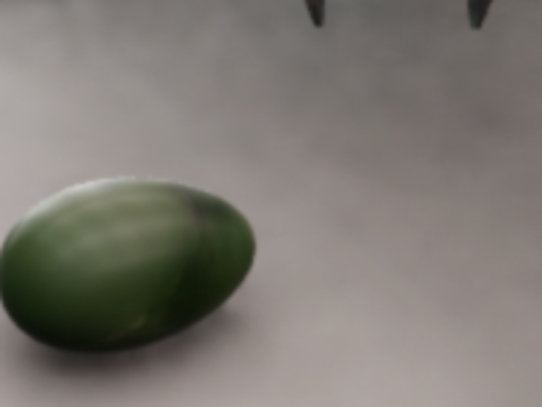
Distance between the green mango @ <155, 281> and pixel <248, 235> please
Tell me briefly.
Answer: About 53 mm, straight-line.
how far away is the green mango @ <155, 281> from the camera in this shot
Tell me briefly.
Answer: It's about 508 mm away.
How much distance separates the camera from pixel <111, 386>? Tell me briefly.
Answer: Maybe 526 mm.
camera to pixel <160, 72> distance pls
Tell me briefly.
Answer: The depth is 744 mm.
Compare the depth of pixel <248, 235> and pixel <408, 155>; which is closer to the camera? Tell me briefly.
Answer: That's pixel <248, 235>.
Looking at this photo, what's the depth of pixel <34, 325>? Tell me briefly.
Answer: Looks like 508 mm.
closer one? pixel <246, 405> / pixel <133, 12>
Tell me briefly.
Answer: The closer one is pixel <246, 405>.
